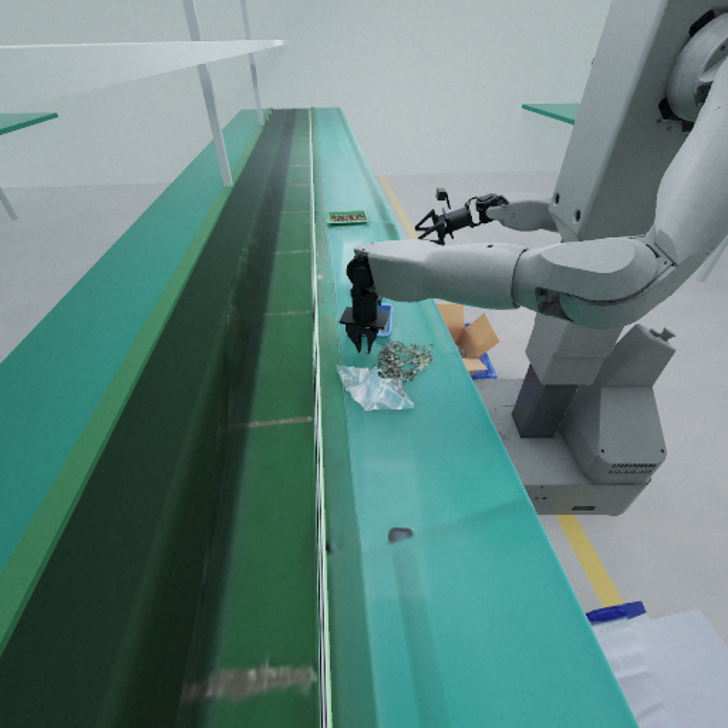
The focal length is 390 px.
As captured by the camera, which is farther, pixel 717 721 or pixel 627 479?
pixel 627 479

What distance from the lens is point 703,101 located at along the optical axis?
2.156 ft

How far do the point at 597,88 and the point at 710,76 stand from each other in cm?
20.7

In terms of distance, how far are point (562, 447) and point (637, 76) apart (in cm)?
104.5

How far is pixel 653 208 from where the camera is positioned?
82.3 centimetres

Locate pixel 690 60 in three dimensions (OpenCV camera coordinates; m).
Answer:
(0.541, -0.503, 0.640)

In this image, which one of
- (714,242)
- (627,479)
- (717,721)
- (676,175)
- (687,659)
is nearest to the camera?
(714,242)

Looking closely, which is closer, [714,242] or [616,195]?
[714,242]

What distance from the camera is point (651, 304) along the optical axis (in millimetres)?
511

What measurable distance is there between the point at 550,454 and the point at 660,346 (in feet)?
1.518

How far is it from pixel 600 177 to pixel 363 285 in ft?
1.740

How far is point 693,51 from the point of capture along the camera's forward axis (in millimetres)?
636

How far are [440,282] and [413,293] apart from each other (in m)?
0.068

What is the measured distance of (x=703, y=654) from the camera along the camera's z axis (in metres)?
0.794

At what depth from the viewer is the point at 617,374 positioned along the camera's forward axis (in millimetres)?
1193

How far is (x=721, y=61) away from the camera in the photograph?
62.1 cm

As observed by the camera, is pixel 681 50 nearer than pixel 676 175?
No

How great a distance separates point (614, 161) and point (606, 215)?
109mm

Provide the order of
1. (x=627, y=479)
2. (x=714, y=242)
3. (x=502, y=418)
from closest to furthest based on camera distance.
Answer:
(x=714, y=242)
(x=627, y=479)
(x=502, y=418)

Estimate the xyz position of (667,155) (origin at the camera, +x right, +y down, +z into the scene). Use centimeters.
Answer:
(59.6, -40.9, 75.8)

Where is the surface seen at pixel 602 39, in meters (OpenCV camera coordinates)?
(0.477, -0.650, 0.773)

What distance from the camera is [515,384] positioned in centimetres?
157.2

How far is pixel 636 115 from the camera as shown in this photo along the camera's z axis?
71.5 centimetres
